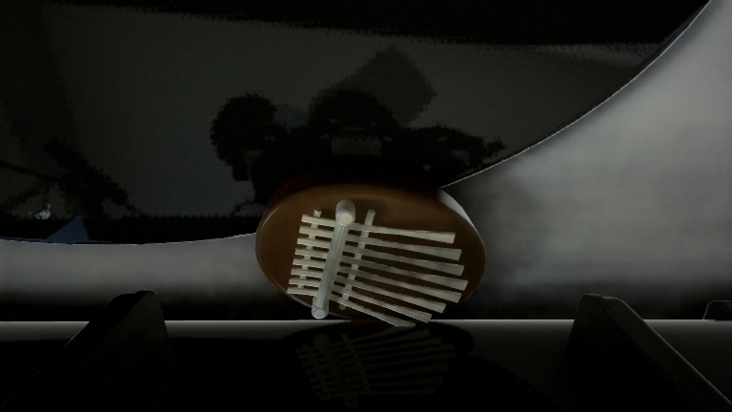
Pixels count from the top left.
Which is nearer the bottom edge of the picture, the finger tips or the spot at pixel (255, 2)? The finger tips
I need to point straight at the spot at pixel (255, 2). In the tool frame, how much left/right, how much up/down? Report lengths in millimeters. Left: 29 mm, then up: 65 mm
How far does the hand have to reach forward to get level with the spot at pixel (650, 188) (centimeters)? 4.0 cm
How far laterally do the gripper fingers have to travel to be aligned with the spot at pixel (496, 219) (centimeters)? Right: 4.5 cm
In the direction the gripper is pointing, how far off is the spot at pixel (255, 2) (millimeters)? 32 mm
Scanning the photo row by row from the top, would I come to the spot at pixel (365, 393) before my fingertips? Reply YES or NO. NO
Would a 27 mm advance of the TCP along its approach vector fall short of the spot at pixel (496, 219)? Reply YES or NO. YES
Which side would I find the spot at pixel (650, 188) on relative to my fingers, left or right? Right
